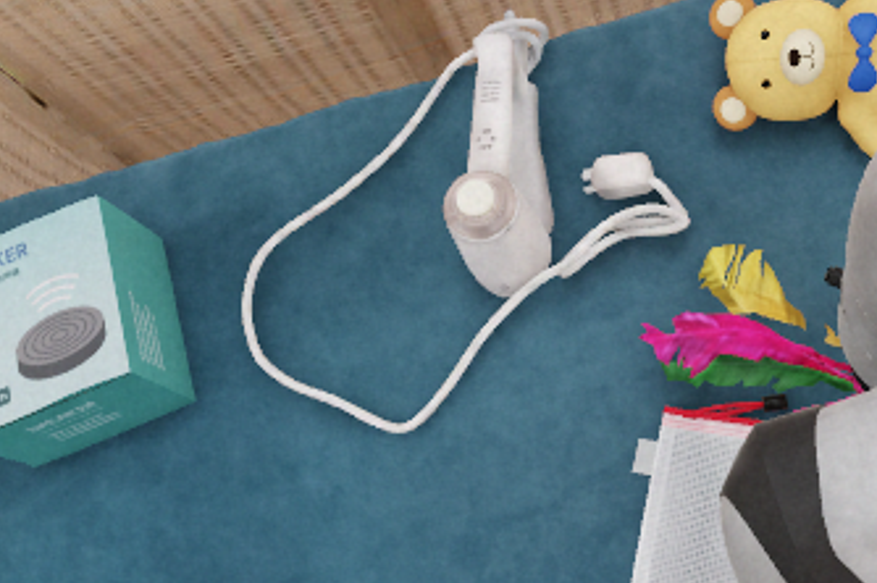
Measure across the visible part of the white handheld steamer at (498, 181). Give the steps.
Physical size ≈ 22.1 cm
Edges: (498, 21), (498, 296)
Size in the image = 296 - 21 = 275 px
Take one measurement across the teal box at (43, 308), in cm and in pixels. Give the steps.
Physical size ≈ 19.0 cm
Edges: (14, 228), (92, 443)
Size in the image = sqrt((92 - 14)^2 + (443 - 228)^2) = 229 px
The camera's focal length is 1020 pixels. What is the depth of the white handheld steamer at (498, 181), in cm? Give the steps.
Distance = focal length * physical size / size in the image = 1020 * 22.1 / 275 = 82.0 cm
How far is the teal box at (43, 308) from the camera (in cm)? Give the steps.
Distance = focal length * physical size / size in the image = 1020 * 19.0 / 229 = 84.6 cm
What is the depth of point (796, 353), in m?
0.675
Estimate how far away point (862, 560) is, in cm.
30.8
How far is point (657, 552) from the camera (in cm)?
73.5
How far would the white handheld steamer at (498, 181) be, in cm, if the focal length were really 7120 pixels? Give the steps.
Distance = focal length * physical size / size in the image = 7120 * 22.1 / 275 = 572.2 cm
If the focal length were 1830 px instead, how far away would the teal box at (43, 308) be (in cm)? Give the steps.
Distance = focal length * physical size / size in the image = 1830 * 19.0 / 229 = 151.8 cm
